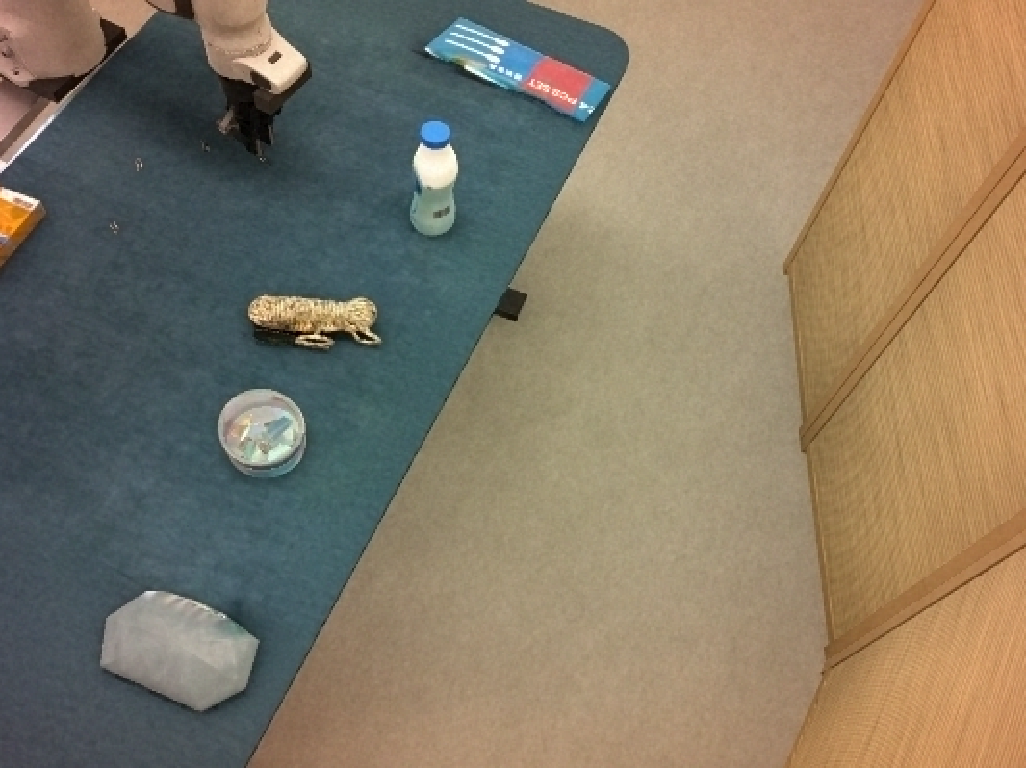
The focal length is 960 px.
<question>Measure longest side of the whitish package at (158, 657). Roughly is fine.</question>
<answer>The longest visible dimension of the whitish package at (158, 657) is 0.2 metres.</answer>
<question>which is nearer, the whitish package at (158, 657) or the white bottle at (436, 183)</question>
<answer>The whitish package at (158, 657) and the white bottle at (436, 183) differ in depth, and the closer of them is the whitish package.</answer>
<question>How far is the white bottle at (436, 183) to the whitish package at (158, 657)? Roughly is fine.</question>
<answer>In the real scene, the white bottle at (436, 183) and the whitish package at (158, 657) are separated by 0.7 metres, point to point.</answer>
